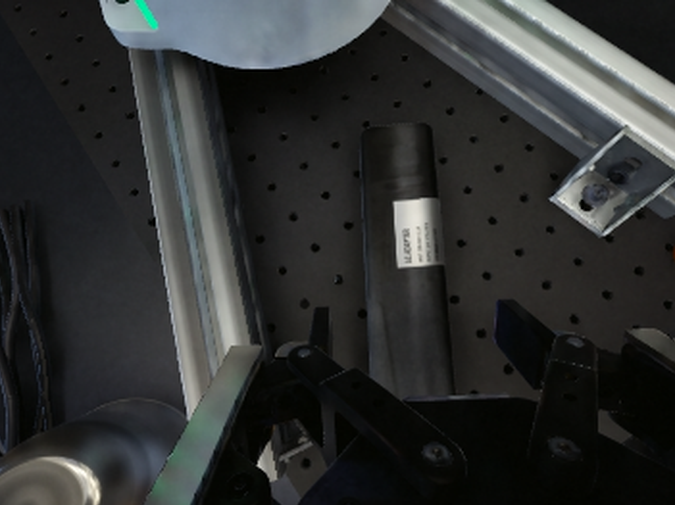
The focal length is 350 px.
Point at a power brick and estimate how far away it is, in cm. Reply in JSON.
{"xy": [400, 152], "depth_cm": 20.3}
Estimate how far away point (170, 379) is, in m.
0.224
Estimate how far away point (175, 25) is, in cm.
16.8
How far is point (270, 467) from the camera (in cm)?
16.6
